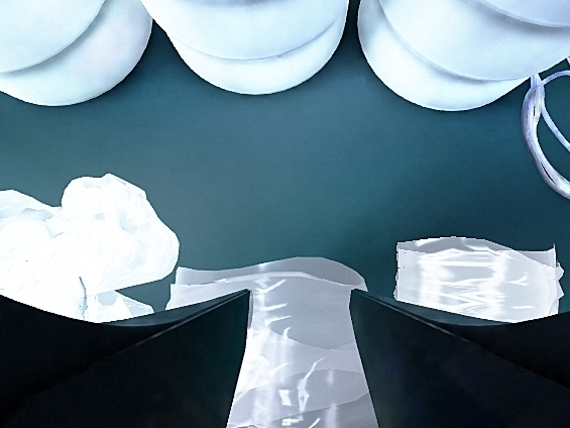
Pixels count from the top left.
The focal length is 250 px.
Prompt: Please tell me the depth of pixel column 133, row 133 as seen from the camera.
Response: 161mm.

Prompt: How far from pixel column 373, row 143 is pixel column 133, row 133?
Response: 151mm.

Prompt: Pixel column 243, row 12 or pixel column 64, row 42: which one is nearer the camera?
Response: Pixel column 243, row 12.

